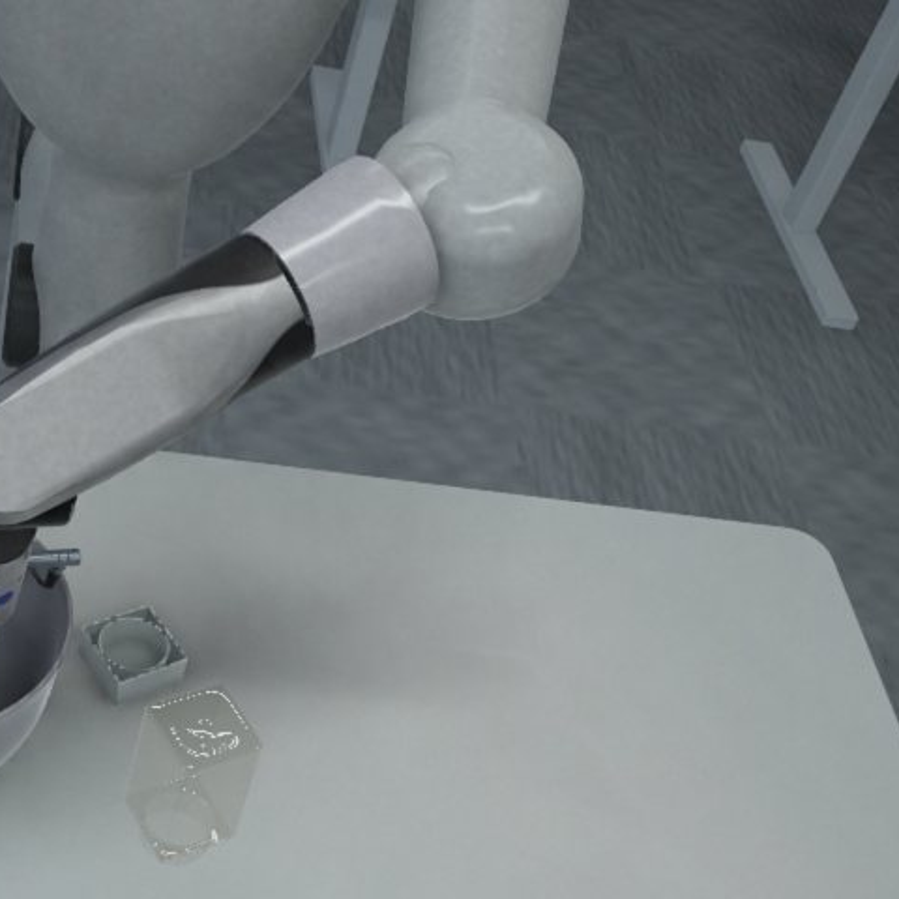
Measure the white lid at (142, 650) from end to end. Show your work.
Real size: about 6.4 cm
Edges: (90, 669), (174, 639)
Apparent size = sqrt((174 - 90)^2 + (669 - 639)^2) = 89 px
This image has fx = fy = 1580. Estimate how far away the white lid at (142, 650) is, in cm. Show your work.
Depth = focal length * real size / apparent size = 1580 * 6.4 / 89 = 113.6 cm
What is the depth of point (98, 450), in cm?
80.3
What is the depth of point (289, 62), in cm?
107.1
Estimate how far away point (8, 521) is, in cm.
79.9
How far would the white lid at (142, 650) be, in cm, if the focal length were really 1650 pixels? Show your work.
Depth = focal length * real size / apparent size = 1650 * 6.4 / 89 = 118.7 cm
